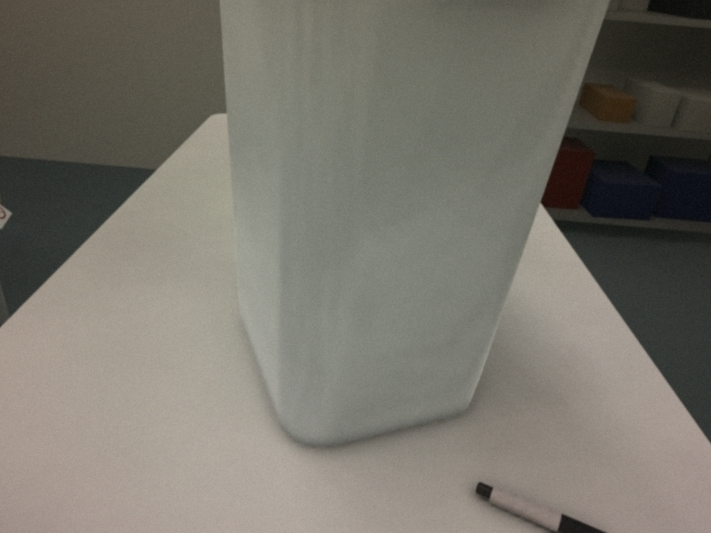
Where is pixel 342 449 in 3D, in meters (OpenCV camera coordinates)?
(-0.009, 0.130, 0.385)

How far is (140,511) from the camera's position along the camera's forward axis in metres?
0.328

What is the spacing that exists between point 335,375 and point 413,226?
11.1 centimetres

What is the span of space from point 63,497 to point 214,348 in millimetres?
166

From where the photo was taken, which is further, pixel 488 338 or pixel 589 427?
pixel 589 427

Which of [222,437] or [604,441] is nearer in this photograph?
[222,437]

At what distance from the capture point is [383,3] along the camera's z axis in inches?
9.04

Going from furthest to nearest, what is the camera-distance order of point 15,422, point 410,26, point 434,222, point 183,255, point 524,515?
1. point 183,255
2. point 15,422
3. point 524,515
4. point 434,222
5. point 410,26

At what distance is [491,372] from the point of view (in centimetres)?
47.4

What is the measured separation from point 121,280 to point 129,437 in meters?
0.217

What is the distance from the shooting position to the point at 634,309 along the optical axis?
6.721ft

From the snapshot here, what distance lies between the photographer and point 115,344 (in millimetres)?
460

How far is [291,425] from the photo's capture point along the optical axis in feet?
1.245

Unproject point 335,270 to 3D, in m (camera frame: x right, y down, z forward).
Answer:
(-0.011, 0.002, 0.300)

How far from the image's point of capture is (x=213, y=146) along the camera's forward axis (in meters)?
0.935

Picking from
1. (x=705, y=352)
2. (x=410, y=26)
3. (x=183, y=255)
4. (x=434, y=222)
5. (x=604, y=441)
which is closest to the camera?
(x=410, y=26)

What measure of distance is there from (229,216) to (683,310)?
77.80 inches

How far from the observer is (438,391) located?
1.296ft

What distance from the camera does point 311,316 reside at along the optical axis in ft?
1.049

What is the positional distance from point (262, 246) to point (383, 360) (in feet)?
0.359

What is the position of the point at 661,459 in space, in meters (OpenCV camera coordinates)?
(0.225, 0.142, 0.405)

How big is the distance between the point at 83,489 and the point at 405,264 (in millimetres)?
247

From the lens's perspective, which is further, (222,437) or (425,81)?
(222,437)
